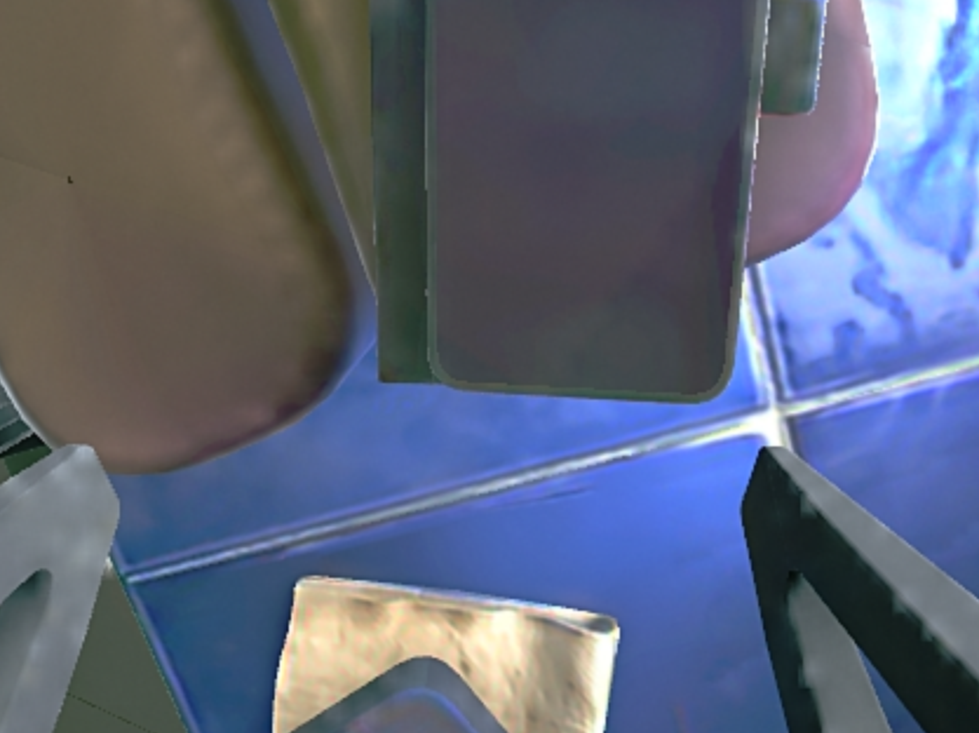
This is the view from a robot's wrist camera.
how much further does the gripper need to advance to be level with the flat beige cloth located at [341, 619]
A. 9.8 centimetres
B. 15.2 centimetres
A.

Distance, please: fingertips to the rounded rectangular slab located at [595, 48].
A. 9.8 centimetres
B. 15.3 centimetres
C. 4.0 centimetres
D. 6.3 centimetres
A.

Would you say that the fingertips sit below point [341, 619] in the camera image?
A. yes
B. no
B.

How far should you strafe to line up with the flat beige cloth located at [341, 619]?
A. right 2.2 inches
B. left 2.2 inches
B.

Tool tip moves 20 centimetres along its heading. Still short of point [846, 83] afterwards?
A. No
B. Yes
A.

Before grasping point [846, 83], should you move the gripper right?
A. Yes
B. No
A.

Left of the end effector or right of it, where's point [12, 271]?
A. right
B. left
B.

